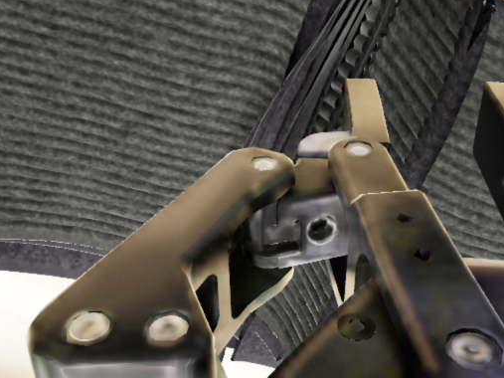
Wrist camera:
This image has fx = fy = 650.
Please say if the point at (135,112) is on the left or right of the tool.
Left.

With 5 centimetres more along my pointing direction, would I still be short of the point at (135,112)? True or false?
True.

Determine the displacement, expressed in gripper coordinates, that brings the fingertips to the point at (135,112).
Left 10.4 centimetres; down 4.5 centimetres; forward 10.1 centimetres.

